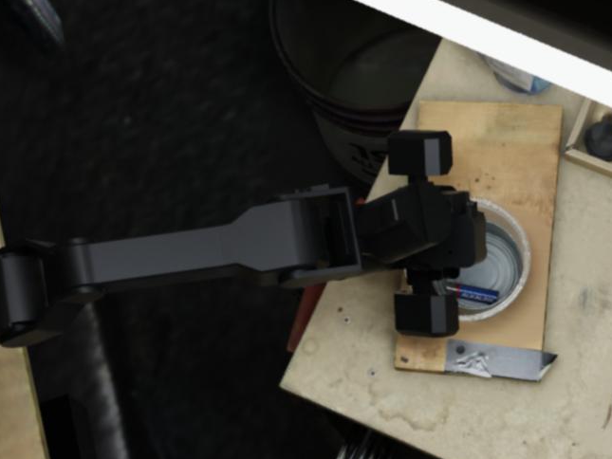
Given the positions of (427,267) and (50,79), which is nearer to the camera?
(427,267)

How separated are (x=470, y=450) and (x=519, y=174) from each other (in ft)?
0.877

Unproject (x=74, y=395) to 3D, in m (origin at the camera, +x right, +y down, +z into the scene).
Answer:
(-0.302, 0.217, 3.640)

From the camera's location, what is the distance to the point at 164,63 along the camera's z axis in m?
3.732

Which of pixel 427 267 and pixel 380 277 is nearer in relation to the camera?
pixel 427 267

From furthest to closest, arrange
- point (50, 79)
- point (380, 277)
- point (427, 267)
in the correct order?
point (50, 79), point (380, 277), point (427, 267)

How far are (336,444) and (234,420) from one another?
682 mm

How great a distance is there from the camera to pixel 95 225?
12.114 ft

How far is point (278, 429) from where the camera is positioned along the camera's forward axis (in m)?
3.590

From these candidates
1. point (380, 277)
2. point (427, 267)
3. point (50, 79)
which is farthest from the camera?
point (50, 79)

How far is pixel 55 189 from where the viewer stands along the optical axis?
3.713 meters

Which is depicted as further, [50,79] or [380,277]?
[50,79]

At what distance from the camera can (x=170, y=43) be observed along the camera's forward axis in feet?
12.264

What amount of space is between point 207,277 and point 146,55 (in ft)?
4.433

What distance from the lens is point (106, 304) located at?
3.664 m

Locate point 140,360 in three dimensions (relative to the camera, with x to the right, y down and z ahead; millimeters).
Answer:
(-215, 171, 3639)

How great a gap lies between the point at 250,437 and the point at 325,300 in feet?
3.078

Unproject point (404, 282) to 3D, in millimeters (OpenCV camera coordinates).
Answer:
(93, 50, 2653)

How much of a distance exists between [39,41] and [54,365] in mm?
626

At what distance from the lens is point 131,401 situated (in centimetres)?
362.7

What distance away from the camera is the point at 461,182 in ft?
8.752

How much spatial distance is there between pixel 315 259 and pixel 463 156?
12.78 inches

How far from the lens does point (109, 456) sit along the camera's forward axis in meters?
3.614
